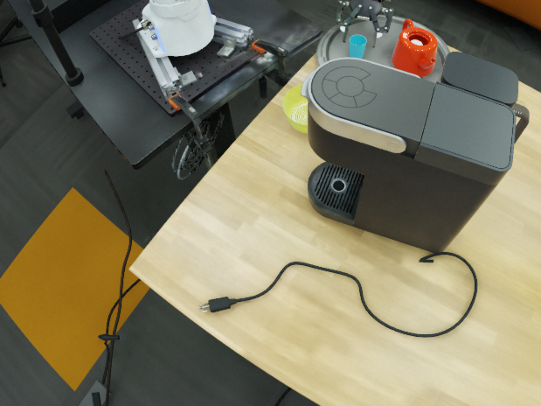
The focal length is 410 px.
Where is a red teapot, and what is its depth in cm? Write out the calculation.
Position in the image: (412, 54)
Opposite edges: (396, 42), (435, 55)
Apparent span = √((435 − 396)² + (55 − 42)²) = 41 px
Physical span ≈ 9.9 cm
Distance = focal length × physical span ÷ apparent span = 410 × 9.9 ÷ 41 = 99.0 cm
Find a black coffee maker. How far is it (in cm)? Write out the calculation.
Position in the image: (384, 158)
Opposite edges: (307, 125), (496, 186)
Apparent span = √((496 − 307)² + (186 − 125)²) = 199 px
Physical span ≈ 27.4 cm
Distance = focal length × physical span ÷ apparent span = 410 × 27.4 ÷ 199 = 56.5 cm
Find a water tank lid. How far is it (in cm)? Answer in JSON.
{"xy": [506, 83], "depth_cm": 57.6}
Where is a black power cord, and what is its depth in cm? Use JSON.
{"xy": [215, 308], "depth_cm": 66.9}
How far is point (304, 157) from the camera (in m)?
0.855
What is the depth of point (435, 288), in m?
0.723
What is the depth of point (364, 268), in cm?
73.9
